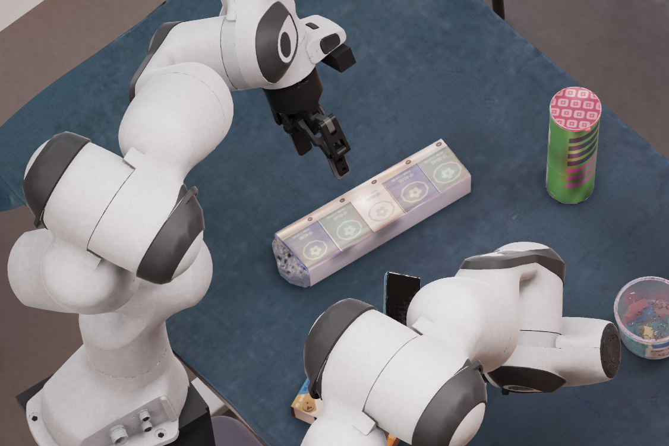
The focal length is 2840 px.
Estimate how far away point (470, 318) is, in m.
3.16
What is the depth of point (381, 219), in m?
3.95
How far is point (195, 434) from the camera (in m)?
3.91
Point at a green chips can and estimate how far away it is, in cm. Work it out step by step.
Pixel: (574, 171)
Edges: (547, 159), (595, 162)
Size in pixels = √((595 - 547)² + (162 - 159)²) = 48 px
True size ≈ 6.7 cm
Depth = focal length × true size / size in pixels = 2840 × 6.7 / 48 = 396.4 cm
